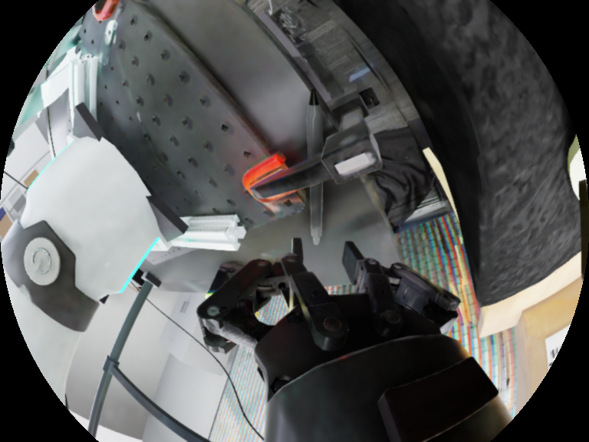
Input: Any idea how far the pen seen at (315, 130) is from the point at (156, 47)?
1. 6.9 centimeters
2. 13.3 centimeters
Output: 2.
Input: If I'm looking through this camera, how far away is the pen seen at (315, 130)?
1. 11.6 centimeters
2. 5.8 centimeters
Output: 1.
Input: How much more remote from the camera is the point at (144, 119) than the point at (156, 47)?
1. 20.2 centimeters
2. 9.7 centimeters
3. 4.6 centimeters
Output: 3.
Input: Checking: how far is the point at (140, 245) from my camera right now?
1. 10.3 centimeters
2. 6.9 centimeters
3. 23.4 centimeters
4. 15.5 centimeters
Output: 4.
